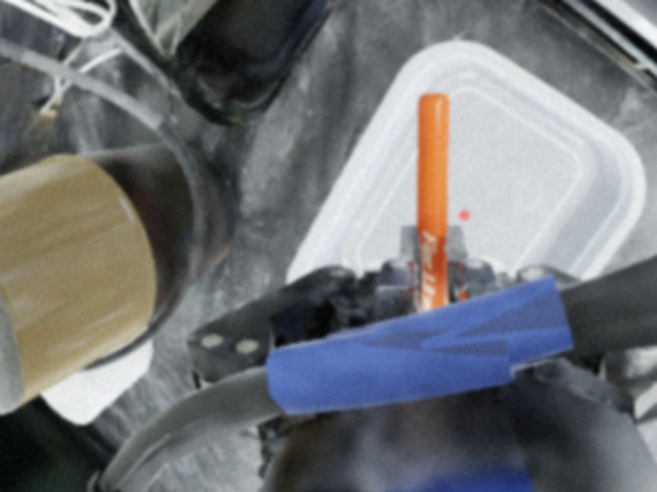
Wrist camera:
1. Checking: how far is the point at (x=263, y=318) from my camera right now in millimeters?
132 millimetres
2. What's the z-distance of the black cord located at (x=180, y=295) from the camera in millimeters?
275 millimetres
3. Is the point at (x=35, y=147) further away from the camera than the point at (x=318, y=407)?
yes
4. Between the point at (x=9, y=49) and the point at (x=157, y=464), which is nearer the lens?
the point at (x=157, y=464)
5. I want the one farther from the camera, the point at (x=92, y=393) or the point at (x=316, y=326).
the point at (x=92, y=393)
